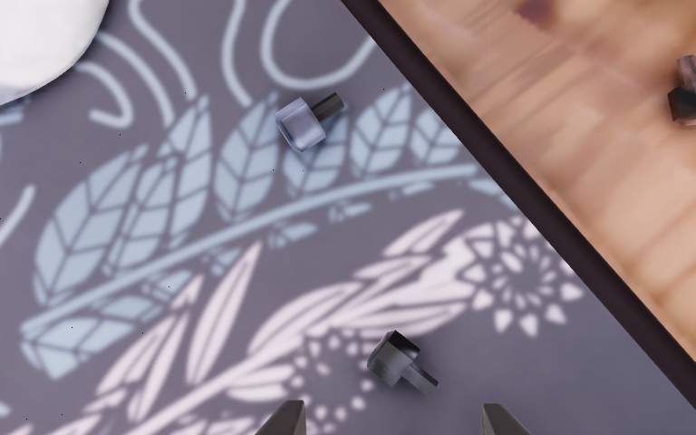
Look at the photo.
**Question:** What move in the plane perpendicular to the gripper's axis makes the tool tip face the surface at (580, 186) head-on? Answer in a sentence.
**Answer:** Lining the jaws up with the surface at (580, 186) requires a translation of 4.3 centimetres right and 1.6 centimetres up.

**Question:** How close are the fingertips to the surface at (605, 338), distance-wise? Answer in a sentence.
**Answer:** Measured from the fingertips, the surface at (605, 338) is 6.3 centimetres away.

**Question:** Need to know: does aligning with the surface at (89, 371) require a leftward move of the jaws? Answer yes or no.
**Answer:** Yes

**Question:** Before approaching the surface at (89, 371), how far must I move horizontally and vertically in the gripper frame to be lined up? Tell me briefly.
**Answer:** Shift 6.5 centimetres left and 1.8 centimetres down.

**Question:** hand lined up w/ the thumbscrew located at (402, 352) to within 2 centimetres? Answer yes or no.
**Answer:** Yes

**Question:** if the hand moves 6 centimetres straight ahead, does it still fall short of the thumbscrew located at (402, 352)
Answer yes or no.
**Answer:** No

